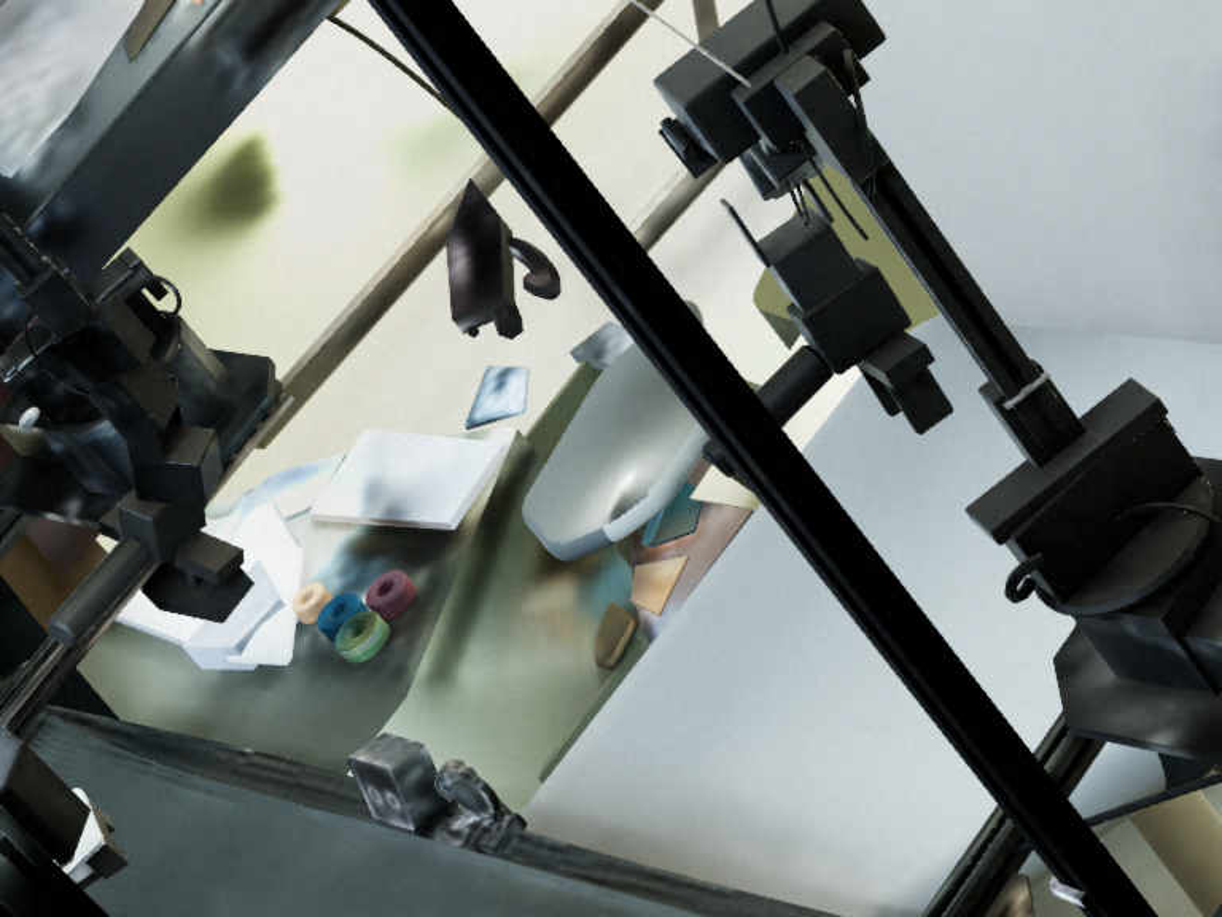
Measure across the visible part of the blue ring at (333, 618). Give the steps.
Actual size ≈ 3.5 cm
Opposite edges: (321, 630), (358, 597)
Size in pixels = √((358 - 321)² + (630 - 597)²) = 50 px
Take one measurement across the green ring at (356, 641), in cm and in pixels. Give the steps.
Actual size ≈ 3.7 cm
Opposite edges: (343, 655), (380, 617)
Size in pixels = √((380 - 343)² + (655 - 617)²) = 53 px
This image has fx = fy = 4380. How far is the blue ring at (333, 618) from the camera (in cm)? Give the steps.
Distance from the camera = focal length · actual size / size in pixels = 4380 · 3.5 / 50 = 306.6 cm
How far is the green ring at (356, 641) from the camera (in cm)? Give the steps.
Distance from the camera = focal length · actual size / size in pixels = 4380 · 3.7 / 53 = 305.8 cm
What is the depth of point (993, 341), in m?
2.10
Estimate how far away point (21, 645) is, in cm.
305.8
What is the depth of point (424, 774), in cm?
245.5
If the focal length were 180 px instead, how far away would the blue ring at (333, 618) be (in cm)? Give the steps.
Distance from the camera = focal length · actual size / size in pixels = 180 · 3.5 / 50 = 12.6 cm
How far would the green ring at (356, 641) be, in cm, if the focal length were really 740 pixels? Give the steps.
Distance from the camera = focal length · actual size / size in pixels = 740 · 3.7 / 53 = 51.7 cm
